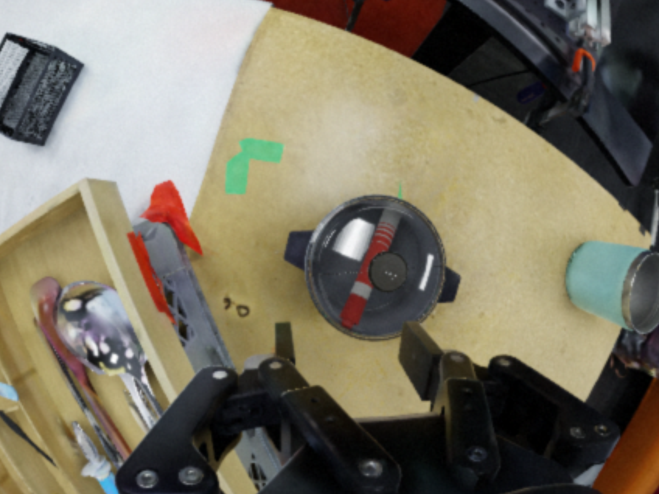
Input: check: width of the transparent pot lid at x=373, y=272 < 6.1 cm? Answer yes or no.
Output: no
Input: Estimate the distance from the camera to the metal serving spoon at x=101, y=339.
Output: It's about 24.0 cm away.
